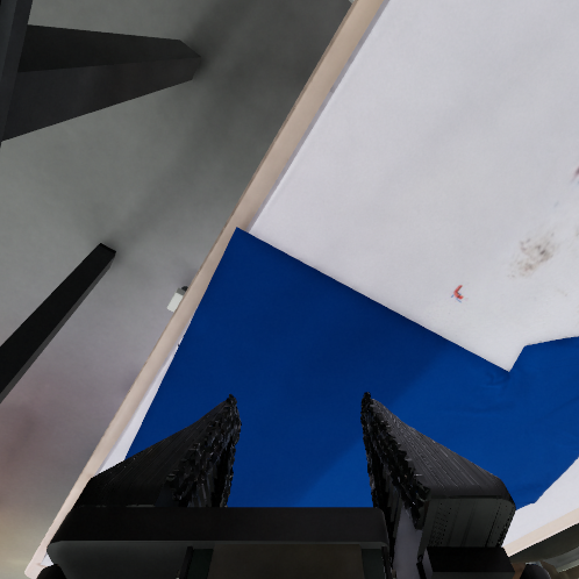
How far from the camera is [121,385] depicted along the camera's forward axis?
3.919 feet

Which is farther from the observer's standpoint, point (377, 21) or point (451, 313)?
point (451, 313)

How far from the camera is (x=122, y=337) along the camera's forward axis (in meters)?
1.108

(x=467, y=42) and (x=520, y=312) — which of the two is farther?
(x=520, y=312)

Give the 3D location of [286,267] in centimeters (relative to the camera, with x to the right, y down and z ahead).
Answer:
(-0.1, -1.1, 25.5)

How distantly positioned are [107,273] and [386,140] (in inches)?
37.02

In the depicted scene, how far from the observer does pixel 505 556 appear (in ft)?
0.255

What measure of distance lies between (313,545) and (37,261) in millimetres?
1119

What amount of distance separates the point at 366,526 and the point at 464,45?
223mm

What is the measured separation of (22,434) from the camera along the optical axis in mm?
1295

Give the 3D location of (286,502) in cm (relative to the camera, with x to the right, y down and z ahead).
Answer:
(-0.2, 23.4, 38.6)

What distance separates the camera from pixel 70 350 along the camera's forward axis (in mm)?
1128

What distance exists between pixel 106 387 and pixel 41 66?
1109 millimetres

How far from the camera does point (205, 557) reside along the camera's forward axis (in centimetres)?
6.9

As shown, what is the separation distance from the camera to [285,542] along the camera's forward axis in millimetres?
70

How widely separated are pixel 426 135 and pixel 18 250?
41.26 inches

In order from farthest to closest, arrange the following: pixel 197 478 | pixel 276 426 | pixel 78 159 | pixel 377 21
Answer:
pixel 78 159 → pixel 276 426 → pixel 377 21 → pixel 197 478

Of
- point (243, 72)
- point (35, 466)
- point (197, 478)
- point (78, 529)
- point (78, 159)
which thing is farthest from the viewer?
point (35, 466)

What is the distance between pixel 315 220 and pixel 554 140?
0.140 meters

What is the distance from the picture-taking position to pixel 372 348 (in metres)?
0.286

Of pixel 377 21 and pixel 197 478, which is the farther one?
pixel 377 21

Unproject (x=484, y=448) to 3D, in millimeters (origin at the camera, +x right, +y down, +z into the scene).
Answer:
(192, 157, 346)

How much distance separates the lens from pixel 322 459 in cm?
35.1
